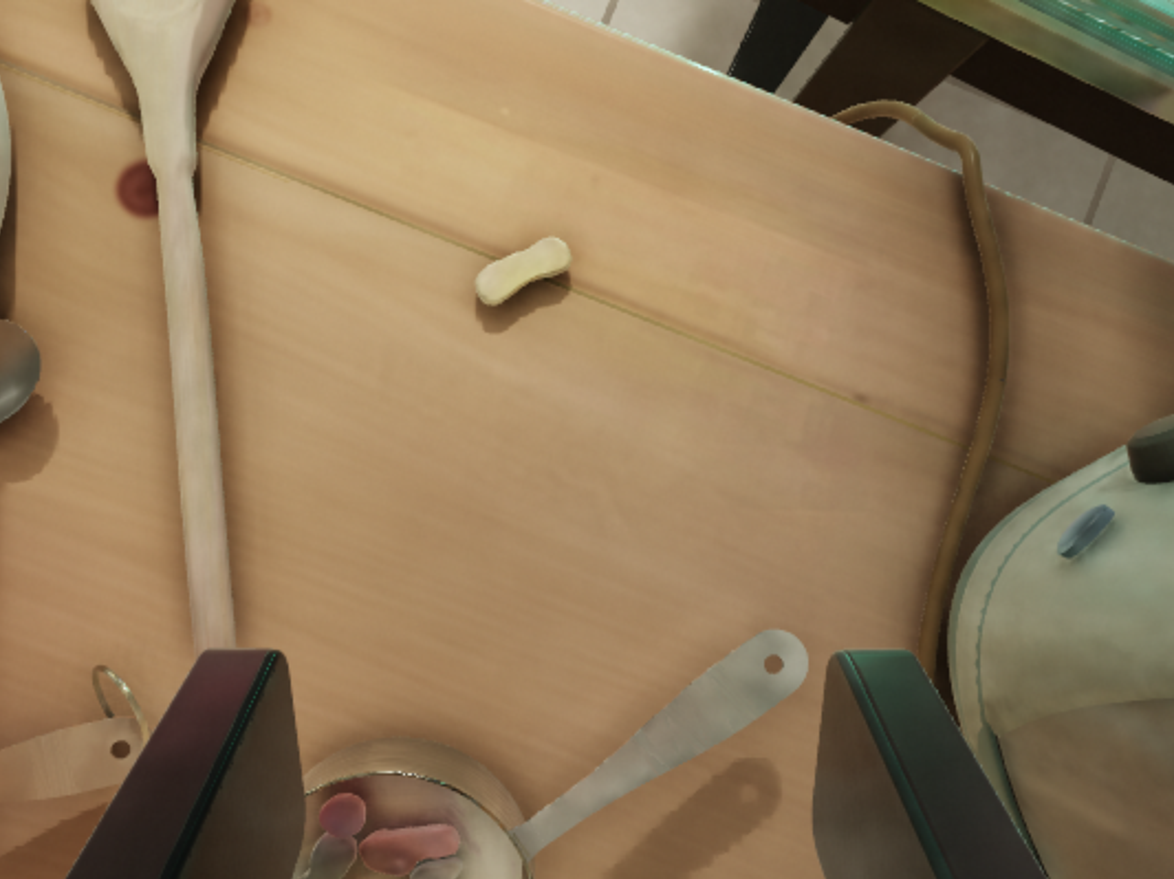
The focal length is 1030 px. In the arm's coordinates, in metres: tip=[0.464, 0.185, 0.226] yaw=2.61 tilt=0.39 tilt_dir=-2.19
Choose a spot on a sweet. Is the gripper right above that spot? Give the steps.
Sweet: at (393, 844)
Going straight down, the gripper lands at: (525, 534)
Error right in the image ≈ -0.041 m
Error up in the image ≈ -0.092 m
Image right, in the arm's axes = (cos(yaw), sin(yaw)) = (cos(2.61), sin(2.61)) = (-0.862, 0.507)
Image up, in the arm's axes = (-sin(yaw), cos(yaw)) = (-0.507, -0.862)
Move = error right * image right + error up * image up = -0.041 * (-0.862, 0.507) + (-0.092) * (-0.507, -0.862) = (0.082, 0.059) m
Target = tip + move = (0.464, 0.185) + (0.082, 0.059) = (0.546, 0.244) m
Distance to move = sqrt(0.082^2 + 0.059^2) = 0.101 m
Lined up (within 0.02 m)? 0.101 >= 0.02, so no
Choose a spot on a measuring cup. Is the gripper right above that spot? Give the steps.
Measuring cup: at (12, 776)
Going straight down, the gripper lands at: (525, 534)
Error right in the image ≈ -0.146 m
Error up in the image ≈ -0.065 m
Image right, in the arm's axes = (cos(yaw), sin(yaw)) = (cos(2.61), sin(2.61)) = (-0.862, 0.507)
Image up, in the arm's axes = (-sin(yaw), cos(yaw)) = (-0.507, -0.862)
Move = error right * image right + error up * image up = -0.146 * (-0.862, 0.507) + (-0.065) * (-0.507, -0.862) = (0.159, -0.018) m
Target = tip + move = (0.464, 0.185) + (0.159, -0.018) = (0.623, 0.167) m
Distance to move = sqrt(0.159^2 + (-0.018)^2) = 0.160 m
Lined up (within 0.02 m)? 0.160 >= 0.02, so no
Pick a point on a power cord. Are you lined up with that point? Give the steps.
Power cord: at (976, 197)
Going straight down, the gripper lands at: (525, 534)
Error right in the image ≈ 0.141 m
Error up in the image ≈ 0.105 m
Image right, in the arm's axes = (cos(yaw), sin(yaw)) = (cos(2.61), sin(2.61)) = (-0.862, 0.507)
Image up, in the arm's axes = (-sin(yaw), cos(yaw)) = (-0.507, -0.862)
Move = error right * image right + error up * image up = 0.141 * (-0.862, 0.507) + 0.105 * (-0.507, -0.862) = (-0.175, -0.019) m
Target = tip + move = (0.464, 0.185) + (-0.175, -0.019) = (0.289, 0.166) m
Distance to move = sqrt((-0.175)^2 + (-0.019)^2) = 0.176 m
Lined up (within 0.02 m)? 0.176 >= 0.02, so no
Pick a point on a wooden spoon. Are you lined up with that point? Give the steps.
Wooden spoon: at (164, 80)
Going straight down, the gripper lands at: (525, 534)
Error right in the image ≈ -0.108 m
Error up in the image ≈ 0.137 m
Image right, in the arm's axes = (cos(yaw), sin(yaw)) = (cos(2.61), sin(2.61)) = (-0.862, 0.507)
Image up, in the arm's axes = (-sin(yaw), cos(yaw)) = (-0.507, -0.862)
Move = error right * image right + error up * image up = -0.108 * (-0.862, 0.507) + 0.137 * (-0.507, -0.862) = (0.024, -0.173) m
Target = tip + move = (0.464, 0.185) + (0.024, -0.173) = (0.488, 0.012) m
Distance to move = sqrt(0.024^2 + (-0.173)^2) = 0.175 m
Lined up (within 0.02 m)? 0.175 >= 0.02, so no
